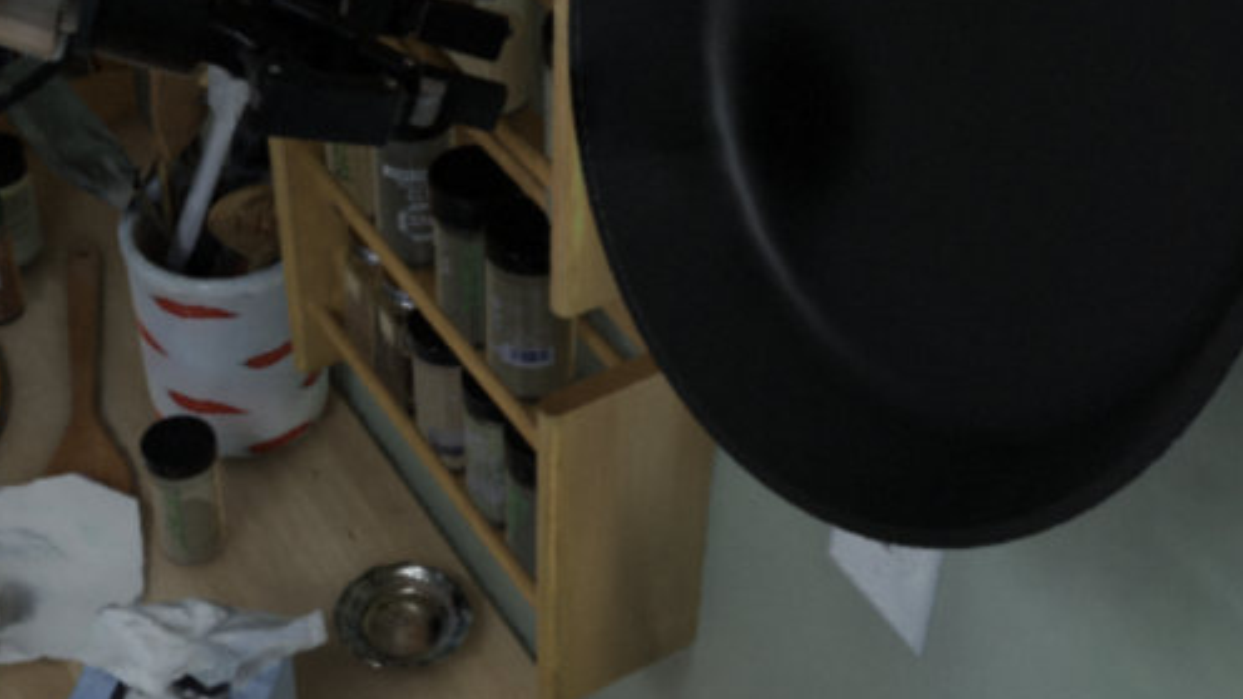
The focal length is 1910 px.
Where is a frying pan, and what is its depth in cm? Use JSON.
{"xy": [1001, 194], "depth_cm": 54.6}
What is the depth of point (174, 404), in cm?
139.6
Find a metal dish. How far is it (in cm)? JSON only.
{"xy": [379, 627], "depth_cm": 131.2}
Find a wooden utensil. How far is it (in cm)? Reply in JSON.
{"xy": [91, 434], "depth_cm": 142.1}
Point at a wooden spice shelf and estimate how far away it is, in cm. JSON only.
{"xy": [650, 494], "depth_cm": 96.1}
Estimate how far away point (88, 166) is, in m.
1.336
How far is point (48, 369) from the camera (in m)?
1.484
